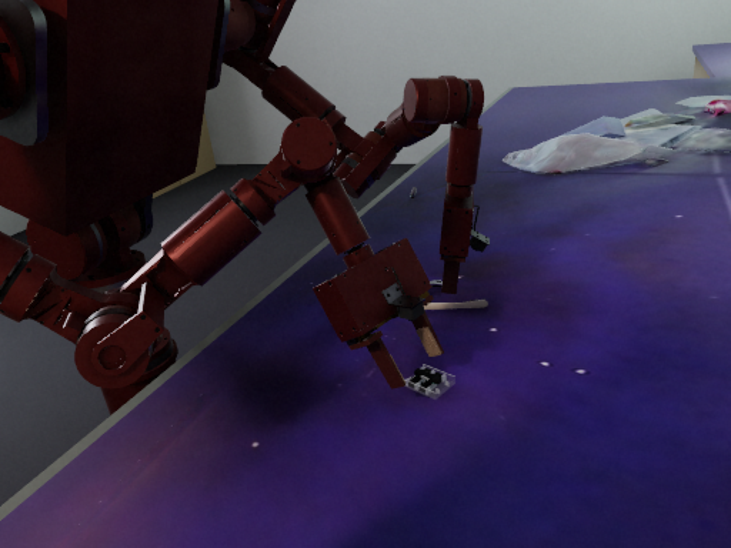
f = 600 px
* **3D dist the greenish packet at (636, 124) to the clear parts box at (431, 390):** 141.3 cm.
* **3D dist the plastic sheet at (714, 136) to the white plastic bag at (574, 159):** 40.5 cm.
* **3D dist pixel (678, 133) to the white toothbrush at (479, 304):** 115.6 cm.
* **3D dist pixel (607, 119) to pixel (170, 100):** 150.4 cm.
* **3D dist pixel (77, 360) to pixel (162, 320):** 8.2 cm.
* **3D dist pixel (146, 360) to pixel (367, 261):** 27.6 cm.
